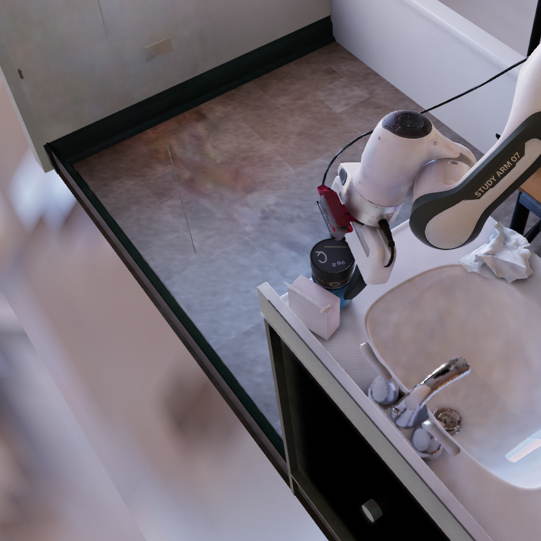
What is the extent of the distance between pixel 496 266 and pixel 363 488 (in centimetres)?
48.8

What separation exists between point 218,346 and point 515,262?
1114mm

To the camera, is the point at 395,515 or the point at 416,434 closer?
the point at 416,434

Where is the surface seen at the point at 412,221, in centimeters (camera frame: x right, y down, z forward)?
(20.2, -7.0, 108.6)

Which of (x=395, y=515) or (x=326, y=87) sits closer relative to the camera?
(x=395, y=515)

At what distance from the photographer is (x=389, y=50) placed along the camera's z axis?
2.861 meters

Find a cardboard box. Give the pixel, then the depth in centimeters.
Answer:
(312, 310), 129.3 centimeters

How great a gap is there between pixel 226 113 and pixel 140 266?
84.3 centimetres

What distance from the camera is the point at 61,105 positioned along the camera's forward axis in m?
2.677

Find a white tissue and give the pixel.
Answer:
(497,255)

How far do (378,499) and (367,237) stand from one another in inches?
20.77

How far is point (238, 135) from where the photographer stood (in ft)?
9.321

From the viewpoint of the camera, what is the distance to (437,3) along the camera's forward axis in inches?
100.65

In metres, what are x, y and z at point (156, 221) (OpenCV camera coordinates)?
(-0.383, -0.164, 2.605)

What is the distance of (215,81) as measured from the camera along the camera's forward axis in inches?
116.30

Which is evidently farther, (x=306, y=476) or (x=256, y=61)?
(x=256, y=61)

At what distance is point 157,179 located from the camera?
2.730 m

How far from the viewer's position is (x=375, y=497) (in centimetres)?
143.9

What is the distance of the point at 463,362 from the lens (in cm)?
121.0
